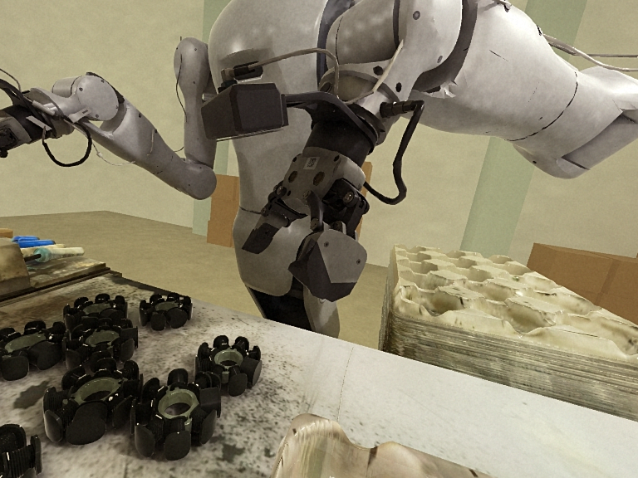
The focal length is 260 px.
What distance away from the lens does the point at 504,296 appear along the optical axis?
64.4cm

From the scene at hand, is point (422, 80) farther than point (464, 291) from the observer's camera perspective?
No

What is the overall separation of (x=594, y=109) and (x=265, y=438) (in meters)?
0.482

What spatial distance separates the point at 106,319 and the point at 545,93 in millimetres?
585

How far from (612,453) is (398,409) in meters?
0.231

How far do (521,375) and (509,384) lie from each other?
0.089ft

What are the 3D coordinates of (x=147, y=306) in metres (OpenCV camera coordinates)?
(-0.290, 0.114, 0.398)

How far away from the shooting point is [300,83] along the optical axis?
45.2cm

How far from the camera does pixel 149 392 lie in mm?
248

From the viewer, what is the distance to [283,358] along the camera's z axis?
38.1 centimetres

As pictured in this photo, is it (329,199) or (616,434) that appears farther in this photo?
(616,434)

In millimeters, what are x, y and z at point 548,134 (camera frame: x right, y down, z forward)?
(246, -116, 340)

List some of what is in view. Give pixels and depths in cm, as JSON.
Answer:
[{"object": "black hub", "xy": [167, 311], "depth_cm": 39.0}]

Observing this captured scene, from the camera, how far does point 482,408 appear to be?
0.376 meters

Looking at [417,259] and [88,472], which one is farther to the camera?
[417,259]

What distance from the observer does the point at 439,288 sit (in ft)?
1.927

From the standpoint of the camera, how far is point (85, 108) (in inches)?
15.45

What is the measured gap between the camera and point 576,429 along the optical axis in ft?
1.242
